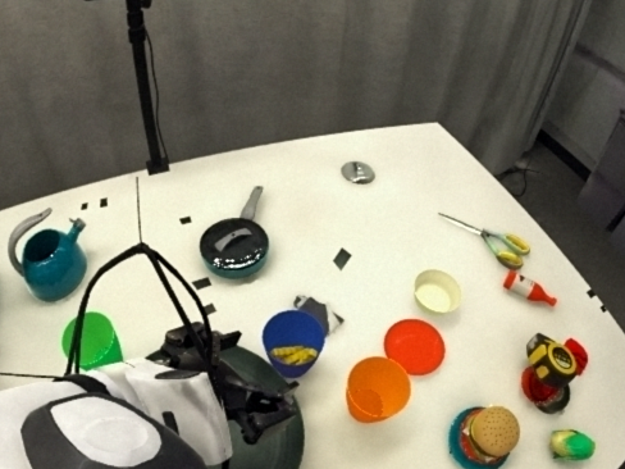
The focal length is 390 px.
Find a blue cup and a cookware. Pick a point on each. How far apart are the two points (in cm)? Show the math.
Blue cup: at (277, 336), depth ≈ 51.0 cm
Cookware: at (237, 237), depth ≈ 61.1 cm
Difference in the image plane ≈ 15.6 cm
Depth difference = 61.1 - 51.0 = 10.1 cm
Total distance = sqrt(difference in the image plane^2 + depth difference^2) = sqrt(15.6^2 + 10.1^2) = 18.6 cm
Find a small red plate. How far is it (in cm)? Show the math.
Position in the image: (425, 355)
Edges: (390, 326), (439, 365)
Span in pixels = sqrt((439 - 390)^2 + (365 - 326)^2) = 63 px
True span ≈ 9.4 cm
Depth = focal length * true span / span in pixels = 390 * 9.4 / 63 = 58.2 cm
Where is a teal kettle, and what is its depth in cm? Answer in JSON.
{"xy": [65, 262], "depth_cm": 52.0}
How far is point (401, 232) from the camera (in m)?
0.711
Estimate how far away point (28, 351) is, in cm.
46.4
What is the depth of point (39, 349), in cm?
47.0
